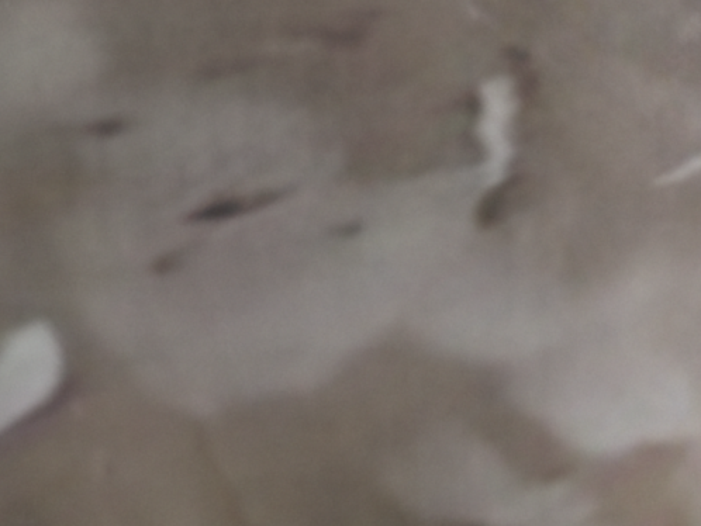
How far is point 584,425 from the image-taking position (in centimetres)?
13.8

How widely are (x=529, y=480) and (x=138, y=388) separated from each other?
53 mm

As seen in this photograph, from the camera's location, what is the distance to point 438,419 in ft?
0.443

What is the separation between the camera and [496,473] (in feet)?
0.448

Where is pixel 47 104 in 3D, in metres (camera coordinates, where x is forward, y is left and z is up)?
(0.126, 0.036, 0.019)

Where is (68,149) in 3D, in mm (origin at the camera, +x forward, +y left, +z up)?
(127, 34, 14)

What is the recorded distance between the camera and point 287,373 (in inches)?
5.19

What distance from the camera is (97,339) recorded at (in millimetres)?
128

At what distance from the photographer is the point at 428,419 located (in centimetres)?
13.5

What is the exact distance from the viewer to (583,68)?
136 mm

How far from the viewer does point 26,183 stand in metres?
0.126

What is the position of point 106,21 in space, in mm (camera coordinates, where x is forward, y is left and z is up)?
(127, 29, 29)

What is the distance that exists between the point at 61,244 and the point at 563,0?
0.230 ft

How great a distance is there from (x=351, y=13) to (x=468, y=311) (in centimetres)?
4.0

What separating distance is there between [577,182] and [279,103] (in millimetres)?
40

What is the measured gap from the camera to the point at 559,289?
137 mm
